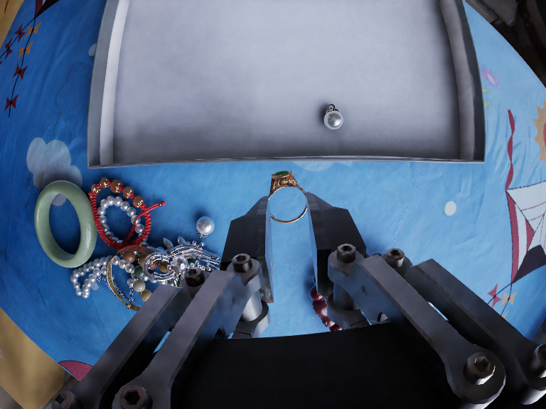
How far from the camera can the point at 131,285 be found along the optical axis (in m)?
0.199

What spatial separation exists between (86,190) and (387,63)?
27.8cm

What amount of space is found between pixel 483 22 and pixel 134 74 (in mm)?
346

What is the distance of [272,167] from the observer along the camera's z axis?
0.638ft

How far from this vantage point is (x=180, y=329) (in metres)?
0.044

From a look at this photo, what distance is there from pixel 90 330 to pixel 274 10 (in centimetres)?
35.3

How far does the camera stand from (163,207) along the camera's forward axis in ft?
0.652

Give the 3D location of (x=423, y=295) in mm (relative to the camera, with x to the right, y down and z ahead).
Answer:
(33, 20, 50)

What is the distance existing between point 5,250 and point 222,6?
36.4 centimetres

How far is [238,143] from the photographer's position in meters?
0.191

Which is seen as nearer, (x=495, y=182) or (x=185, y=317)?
(x=185, y=317)

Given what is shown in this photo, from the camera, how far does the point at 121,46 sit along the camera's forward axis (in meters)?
0.180

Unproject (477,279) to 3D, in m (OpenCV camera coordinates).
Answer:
(0.204, 0.075, 0.206)

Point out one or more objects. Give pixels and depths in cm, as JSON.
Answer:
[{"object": "green jade bangle", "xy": [85, 229], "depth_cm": 18.4}, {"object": "red cord bracelet", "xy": [94, 191], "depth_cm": 19.0}, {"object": "white pearl necklace", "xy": [91, 266], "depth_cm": 19.8}, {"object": "gold ring", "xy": [280, 180], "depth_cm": 12.9}, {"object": "pearl jewelry", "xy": [332, 114], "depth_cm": 17.5}, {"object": "silver brooch", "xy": [188, 248], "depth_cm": 19.2}]

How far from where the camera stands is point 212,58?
0.183 m

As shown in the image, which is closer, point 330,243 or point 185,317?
point 185,317

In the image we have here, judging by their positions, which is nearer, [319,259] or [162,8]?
[319,259]

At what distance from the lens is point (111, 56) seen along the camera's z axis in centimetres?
17.1
